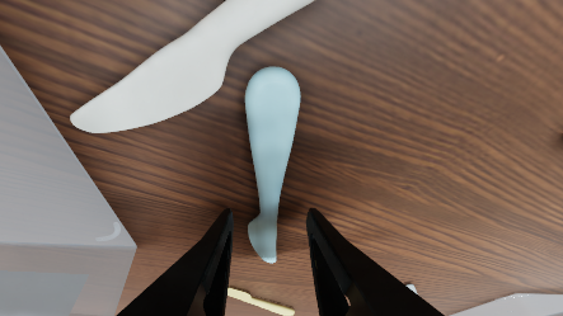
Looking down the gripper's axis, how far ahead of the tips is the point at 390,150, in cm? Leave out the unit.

0.7

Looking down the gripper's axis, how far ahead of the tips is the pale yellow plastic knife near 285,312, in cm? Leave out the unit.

3.4

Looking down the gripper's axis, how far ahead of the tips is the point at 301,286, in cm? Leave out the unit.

3.3

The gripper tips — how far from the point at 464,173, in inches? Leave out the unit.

4.5

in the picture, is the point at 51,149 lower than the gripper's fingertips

no

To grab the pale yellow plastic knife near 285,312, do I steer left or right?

right

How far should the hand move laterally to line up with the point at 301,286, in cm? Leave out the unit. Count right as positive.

4.3

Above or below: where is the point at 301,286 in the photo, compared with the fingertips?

below

